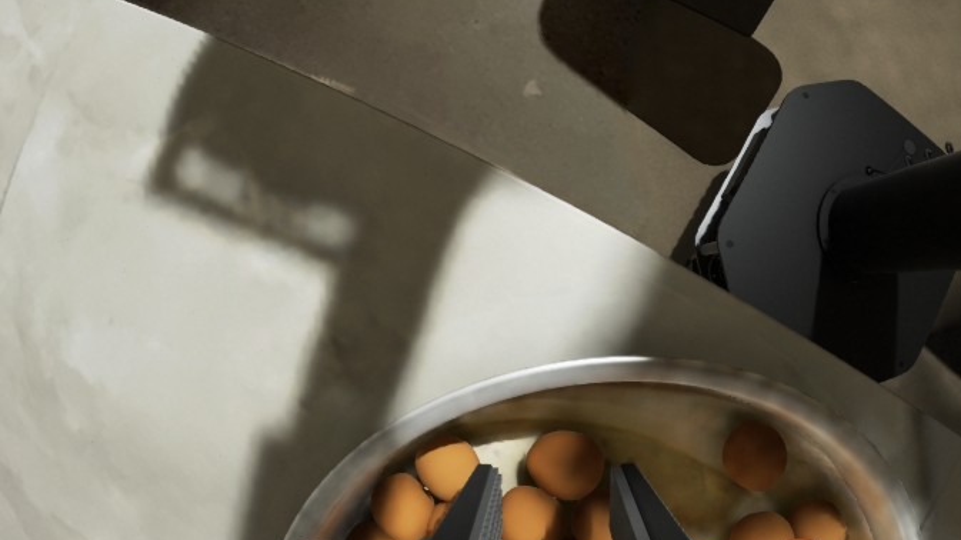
<question>Quick check: width of the orange-brown ball located at column 556, row 472? Tell me briefly.</question>
<answer>That'd be about 2.8 cm.</answer>
